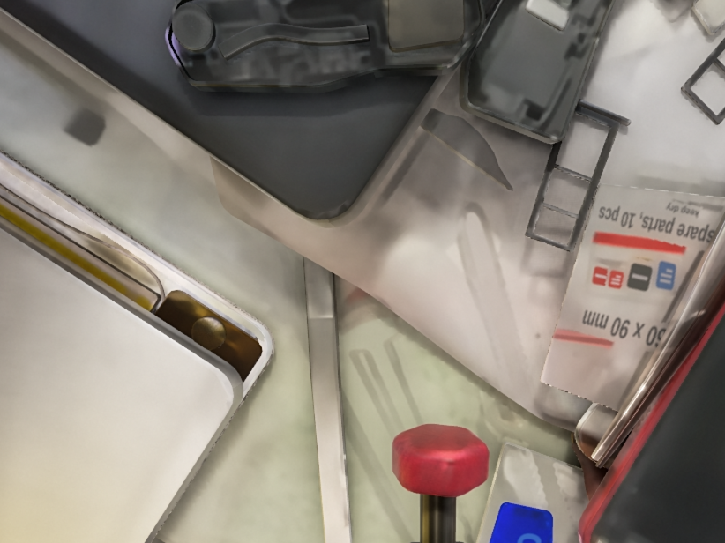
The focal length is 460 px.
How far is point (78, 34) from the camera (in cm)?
10.8
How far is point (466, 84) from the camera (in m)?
0.113
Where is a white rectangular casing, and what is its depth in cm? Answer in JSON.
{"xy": [11, 186], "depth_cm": 14.0}
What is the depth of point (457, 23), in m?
0.101
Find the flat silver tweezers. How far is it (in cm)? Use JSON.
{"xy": [327, 444], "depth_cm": 15.2}
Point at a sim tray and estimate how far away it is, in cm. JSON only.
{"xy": [602, 118], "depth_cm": 12.4}
